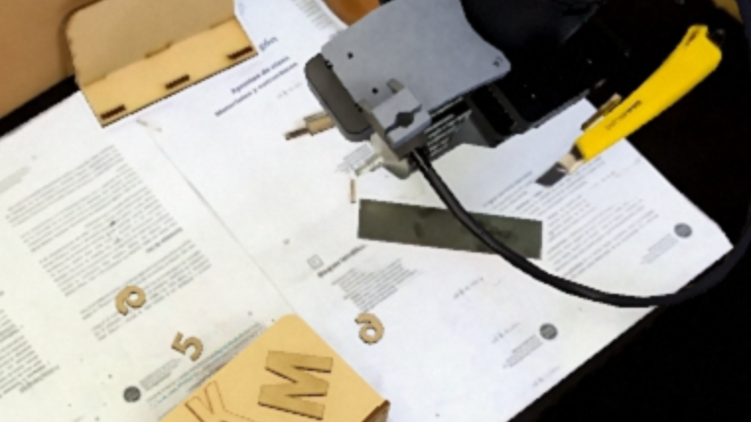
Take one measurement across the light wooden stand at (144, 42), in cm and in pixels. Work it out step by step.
Real size ≈ 10.2 cm
Opposite edges: (75, 74), (234, 2)
Apparent size = sqrt((234 - 75)^2 + (74 - 2)^2) = 175 px
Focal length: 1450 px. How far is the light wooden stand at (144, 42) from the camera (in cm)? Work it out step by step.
Depth = focal length * real size / apparent size = 1450 * 10.2 / 175 = 84.5 cm
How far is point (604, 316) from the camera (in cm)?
75.4
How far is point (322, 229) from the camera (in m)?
0.774
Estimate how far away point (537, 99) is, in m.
0.662
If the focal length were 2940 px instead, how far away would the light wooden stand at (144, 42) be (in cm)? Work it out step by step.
Depth = focal length * real size / apparent size = 2940 * 10.2 / 175 = 171.4 cm
